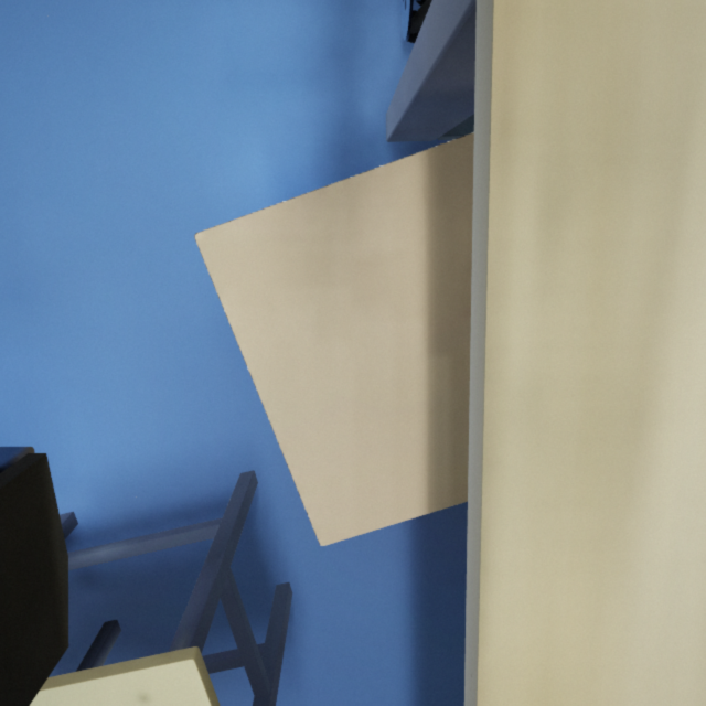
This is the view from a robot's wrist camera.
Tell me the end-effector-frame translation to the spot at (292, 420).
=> left by 0.058 m, then down by 0.129 m, then forward by 0.423 m
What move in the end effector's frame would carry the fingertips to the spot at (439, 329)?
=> right by 0.063 m, then down by 0.050 m, then forward by 0.420 m
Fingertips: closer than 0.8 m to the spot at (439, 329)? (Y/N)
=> Y
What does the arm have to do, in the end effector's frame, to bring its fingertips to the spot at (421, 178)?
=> right by 0.045 m, then up by 0.068 m, then forward by 0.415 m
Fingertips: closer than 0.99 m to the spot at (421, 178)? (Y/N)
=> Y
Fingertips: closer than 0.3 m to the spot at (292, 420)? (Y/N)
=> N
